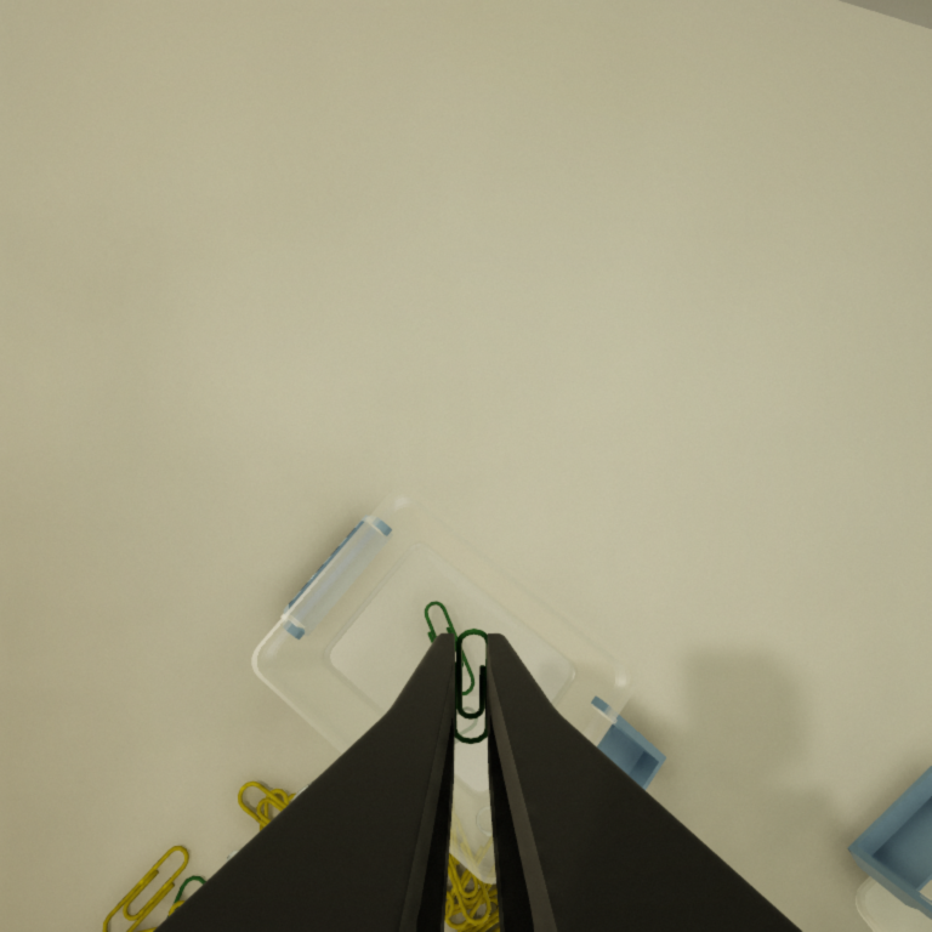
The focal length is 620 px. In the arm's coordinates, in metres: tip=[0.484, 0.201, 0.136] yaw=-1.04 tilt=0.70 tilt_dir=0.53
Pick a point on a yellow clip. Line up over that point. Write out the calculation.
Yellow clip: pixel (134, 918)
Spot straight below the gripper: (467, 651)
Error right in the picture ~ -0.093 m
Error up in the picture ~ -0.071 m
Picture right, in the arm's axes = (cos(yaw), sin(yaw)) = (cos(-1.04), sin(-1.04)) = (0.506, -0.862)
Picture up, in the arm's axes = (-sin(yaw), cos(yaw)) = (0.862, 0.506)
Move = error right * picture right + error up * picture up = -0.093 * (0.506, -0.862) + (-0.071) * (0.862, 0.506) = (-0.108, 0.044) m
Target = tip + move = (0.484, 0.201) + (-0.108, 0.044) = (0.376, 0.245) m
Length of the move = sqrt((-0.108)**2 + 0.044**2) = 0.117 m
Lined up to begin with (within 0.02 m)? 0.117 >= 0.02, so no
